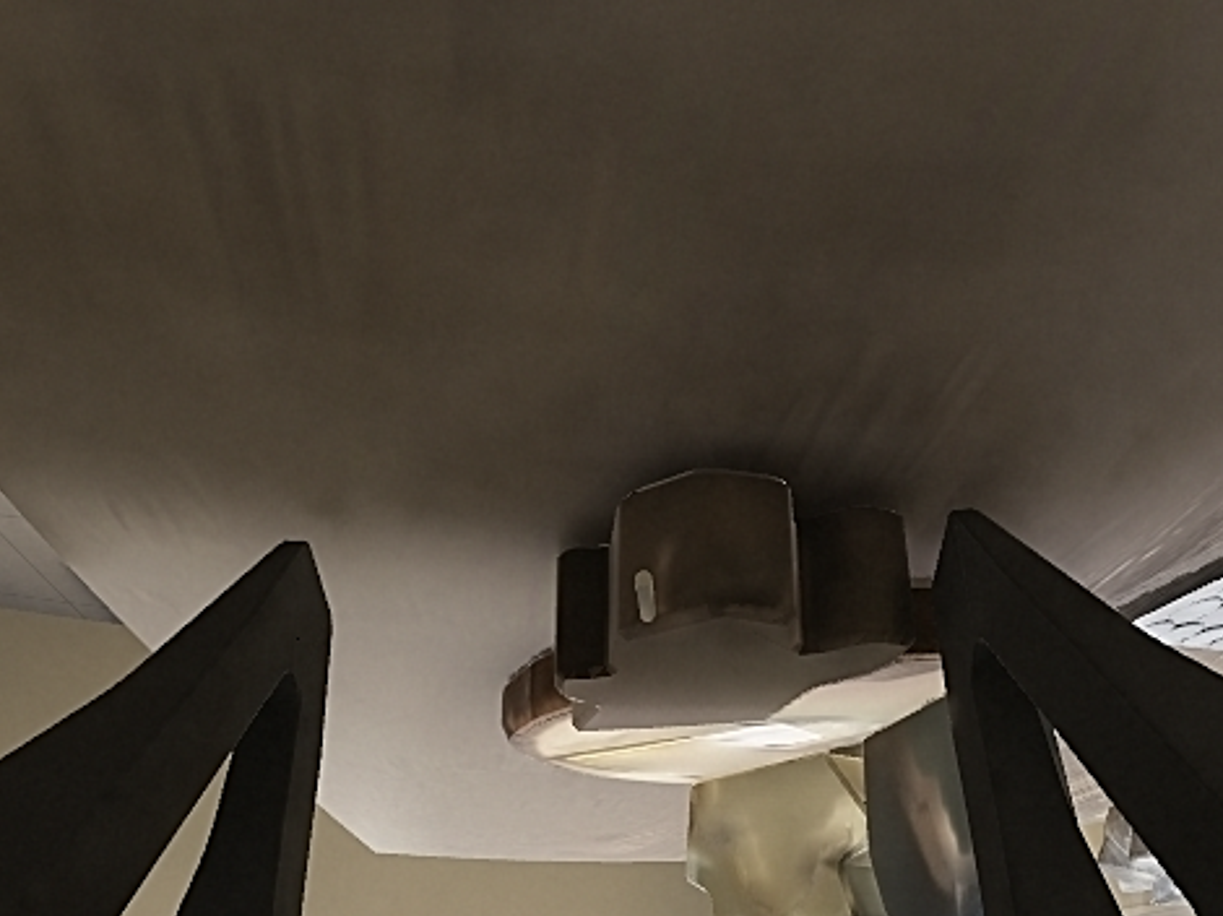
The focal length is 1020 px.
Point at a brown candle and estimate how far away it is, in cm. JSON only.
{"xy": [631, 610], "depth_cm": 10.0}
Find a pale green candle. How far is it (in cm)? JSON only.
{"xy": [797, 849], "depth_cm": 17.9}
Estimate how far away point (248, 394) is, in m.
0.10
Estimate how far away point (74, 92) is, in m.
0.06
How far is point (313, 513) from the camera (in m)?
0.12
